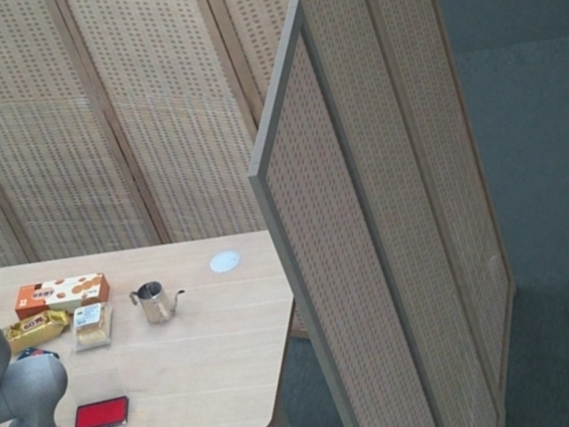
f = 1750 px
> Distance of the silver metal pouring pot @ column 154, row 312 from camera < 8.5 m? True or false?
True
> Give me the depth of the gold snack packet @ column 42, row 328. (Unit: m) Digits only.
4.26
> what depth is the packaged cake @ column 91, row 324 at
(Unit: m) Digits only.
4.21
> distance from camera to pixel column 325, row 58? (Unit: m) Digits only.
3.39
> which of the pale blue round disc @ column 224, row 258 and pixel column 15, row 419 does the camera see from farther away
pale blue round disc @ column 224, row 258
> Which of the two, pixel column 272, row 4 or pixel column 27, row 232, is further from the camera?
pixel column 27, row 232
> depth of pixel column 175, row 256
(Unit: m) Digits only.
4.39
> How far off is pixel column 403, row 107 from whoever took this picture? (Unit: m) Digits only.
3.99
